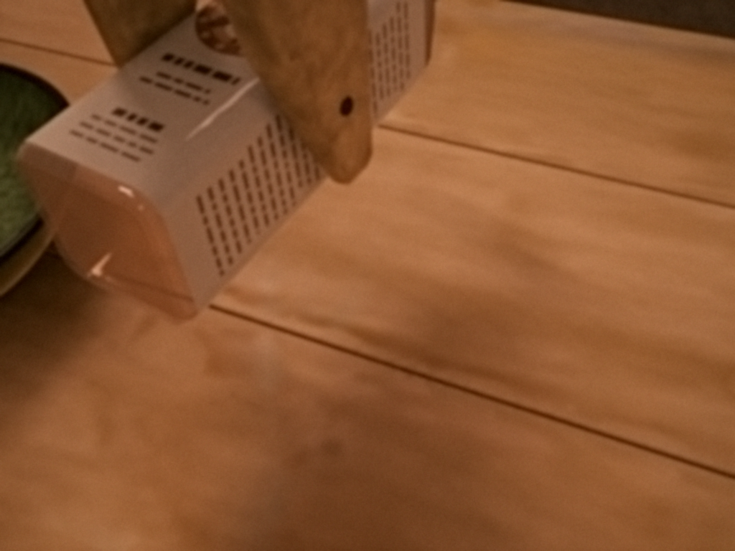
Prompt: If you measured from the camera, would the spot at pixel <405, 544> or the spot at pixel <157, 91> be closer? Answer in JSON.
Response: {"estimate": "spot at pixel <157, 91>"}

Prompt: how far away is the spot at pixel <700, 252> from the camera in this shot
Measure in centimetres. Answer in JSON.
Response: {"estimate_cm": 38.5}

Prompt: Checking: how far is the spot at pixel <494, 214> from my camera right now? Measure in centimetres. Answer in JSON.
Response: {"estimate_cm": 40.9}

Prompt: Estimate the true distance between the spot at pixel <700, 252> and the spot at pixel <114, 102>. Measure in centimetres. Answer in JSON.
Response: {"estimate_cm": 27.7}

